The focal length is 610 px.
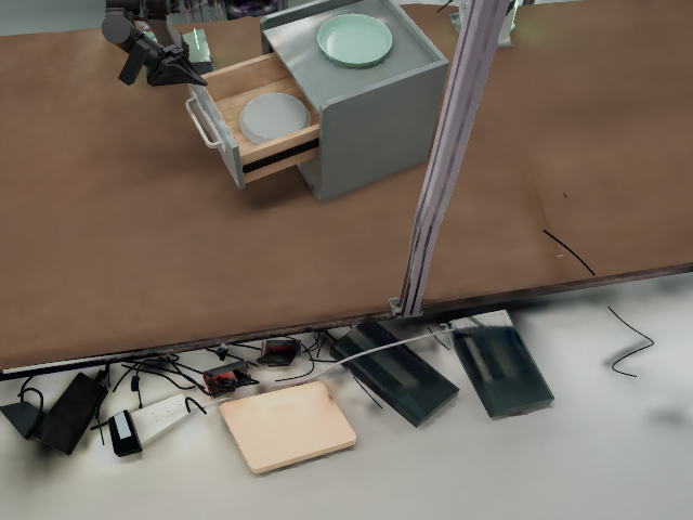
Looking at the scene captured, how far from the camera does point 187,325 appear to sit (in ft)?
4.786

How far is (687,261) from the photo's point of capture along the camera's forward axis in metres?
1.606

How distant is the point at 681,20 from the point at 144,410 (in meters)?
2.181

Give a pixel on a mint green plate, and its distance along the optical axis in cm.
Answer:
[355, 40], 152.7 cm

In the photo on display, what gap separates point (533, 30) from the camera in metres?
2.096

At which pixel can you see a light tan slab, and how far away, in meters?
(298,413), 1.318 meters

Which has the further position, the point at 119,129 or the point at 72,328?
the point at 119,129

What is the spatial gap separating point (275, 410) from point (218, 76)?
84.2cm

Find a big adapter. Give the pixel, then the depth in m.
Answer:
(79,398), 1.330 m

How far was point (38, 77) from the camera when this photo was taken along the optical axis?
188.0cm

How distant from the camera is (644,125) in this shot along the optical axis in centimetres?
187.9

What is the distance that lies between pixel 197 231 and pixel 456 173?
0.813 m

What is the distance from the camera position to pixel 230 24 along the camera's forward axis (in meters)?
2.048

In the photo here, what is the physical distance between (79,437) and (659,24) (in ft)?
7.327

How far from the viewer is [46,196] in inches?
64.73

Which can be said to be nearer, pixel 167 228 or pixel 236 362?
pixel 236 362

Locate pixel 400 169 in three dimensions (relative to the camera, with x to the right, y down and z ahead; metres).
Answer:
(0.152, -0.257, 1.728)

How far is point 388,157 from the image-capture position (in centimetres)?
165.1

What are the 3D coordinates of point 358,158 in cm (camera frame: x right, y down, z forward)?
(3.3, -26.5, 158.8)

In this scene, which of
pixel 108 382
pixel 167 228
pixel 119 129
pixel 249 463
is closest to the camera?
pixel 249 463
